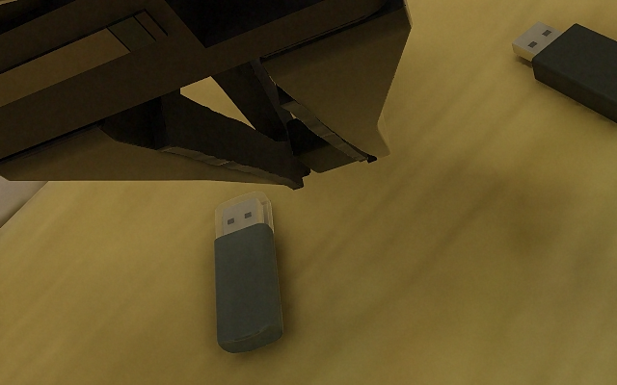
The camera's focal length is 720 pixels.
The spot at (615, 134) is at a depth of 20.2 centimetres.
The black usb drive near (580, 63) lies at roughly 21.0 centimetres from the camera.
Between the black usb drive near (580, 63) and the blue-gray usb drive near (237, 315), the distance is 12.3 centimetres.
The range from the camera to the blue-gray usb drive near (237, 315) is 20.2 centimetres.
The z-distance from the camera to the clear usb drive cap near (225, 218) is 22.9 centimetres.
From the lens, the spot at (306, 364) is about 19.5 centimetres away.
